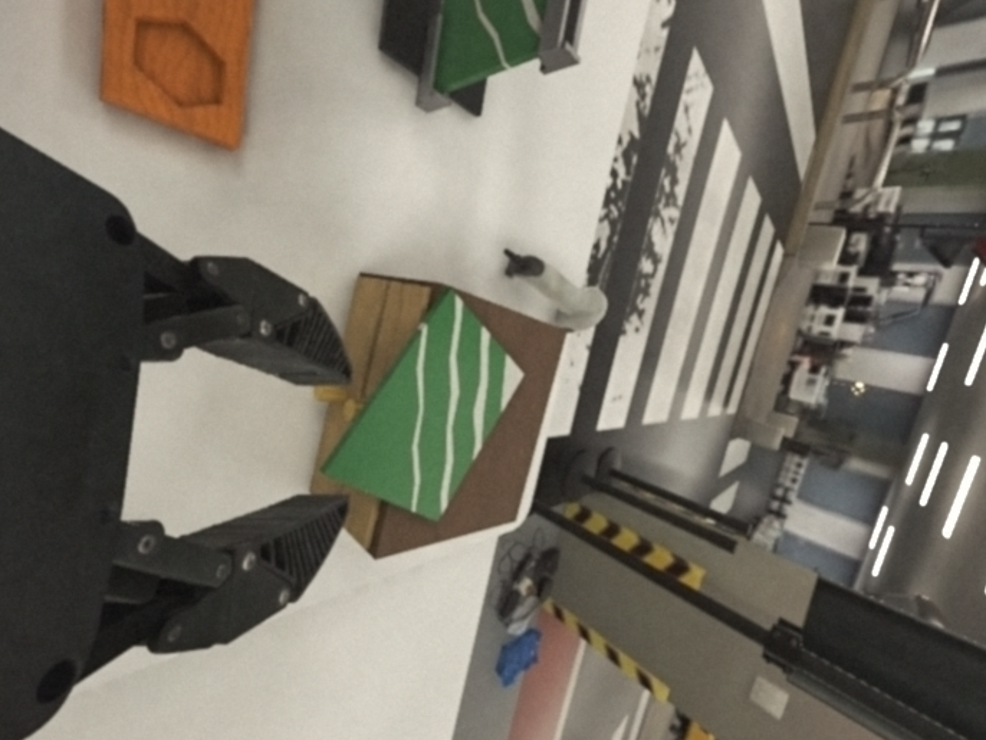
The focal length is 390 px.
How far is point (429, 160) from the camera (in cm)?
38.7
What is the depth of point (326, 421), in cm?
36.0
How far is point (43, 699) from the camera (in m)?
0.06
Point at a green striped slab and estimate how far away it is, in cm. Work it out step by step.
Pixel: (453, 388)
Opposite edges: (377, 496), (489, 334)
Apparent span = √((489 − 377)² + (496 − 334)²) = 197 px
Actual span ≈ 14.9 cm
Depth = focal length × actual span / apparent span = 390 × 14.9 / 197 = 29.5 cm
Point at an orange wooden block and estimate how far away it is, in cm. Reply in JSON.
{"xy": [167, 22], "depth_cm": 23.1}
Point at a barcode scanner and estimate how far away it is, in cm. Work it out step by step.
Pixel: (555, 285)
Opposite edges: (506, 269), (600, 320)
Apparent span = √((600 − 506)² + (320 − 269)²) = 107 px
Actual span ≈ 14.5 cm
Depth = focal length × actual span / apparent span = 390 × 14.5 / 107 = 52.9 cm
